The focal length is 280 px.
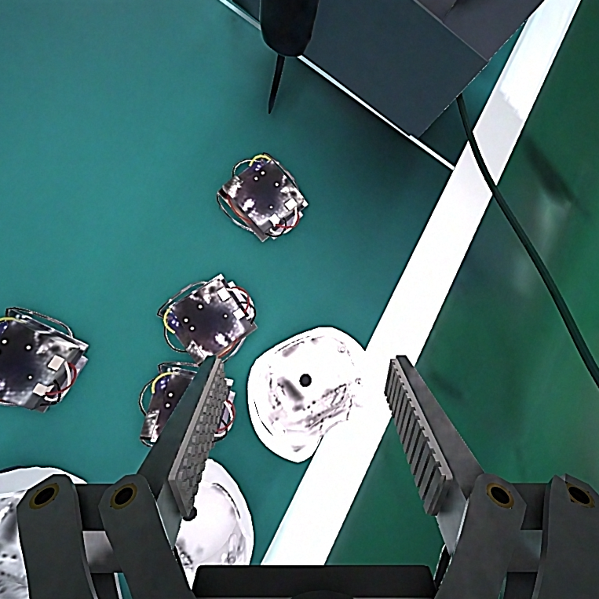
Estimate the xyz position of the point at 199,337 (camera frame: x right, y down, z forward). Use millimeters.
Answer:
(-70, 27, 194)

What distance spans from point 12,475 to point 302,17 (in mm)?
313

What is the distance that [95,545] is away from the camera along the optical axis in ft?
0.233

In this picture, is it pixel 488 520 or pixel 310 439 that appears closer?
pixel 488 520

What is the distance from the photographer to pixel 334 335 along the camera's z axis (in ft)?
0.681

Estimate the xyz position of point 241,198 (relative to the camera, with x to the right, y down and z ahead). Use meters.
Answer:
(-0.043, -0.075, 0.206)

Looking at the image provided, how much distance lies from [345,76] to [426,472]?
10.68 inches

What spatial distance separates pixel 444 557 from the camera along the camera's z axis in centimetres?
8.2

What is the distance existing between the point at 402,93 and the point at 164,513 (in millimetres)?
281

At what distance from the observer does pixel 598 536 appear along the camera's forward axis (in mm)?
63

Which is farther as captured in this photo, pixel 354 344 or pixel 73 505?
pixel 354 344

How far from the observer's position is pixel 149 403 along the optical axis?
0.192 meters

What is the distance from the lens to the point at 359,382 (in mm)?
200

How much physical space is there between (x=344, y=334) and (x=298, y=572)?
13.9 centimetres

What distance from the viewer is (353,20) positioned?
0.613 feet

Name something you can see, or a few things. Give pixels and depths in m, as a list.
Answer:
- black electric screwdriver (292, 27): 0.163 m
- dark wired component (270, 208): 0.211 m

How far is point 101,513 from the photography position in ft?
0.220

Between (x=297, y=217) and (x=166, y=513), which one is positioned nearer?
(x=166, y=513)
